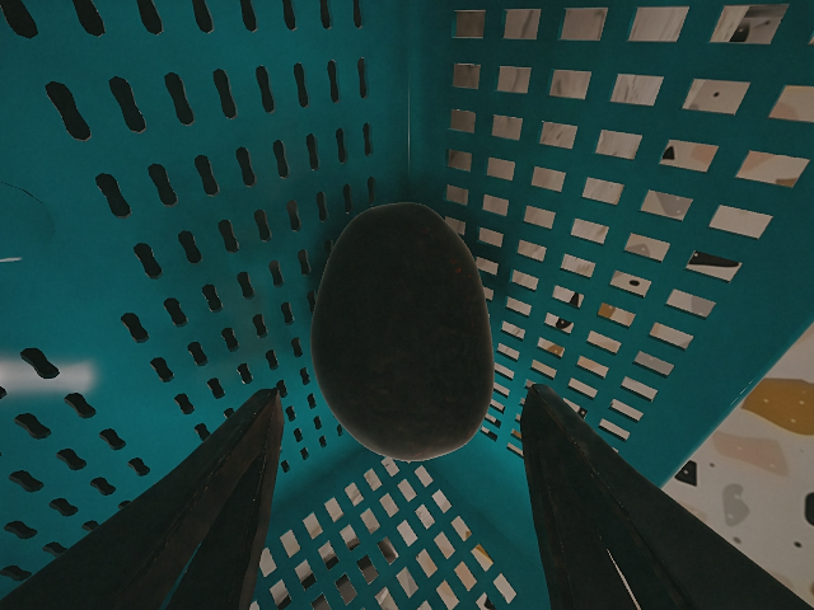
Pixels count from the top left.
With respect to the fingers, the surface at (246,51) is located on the left.
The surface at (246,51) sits three inches from the camera.
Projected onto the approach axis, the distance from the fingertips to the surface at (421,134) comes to two inches.
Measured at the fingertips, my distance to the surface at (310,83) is three inches.
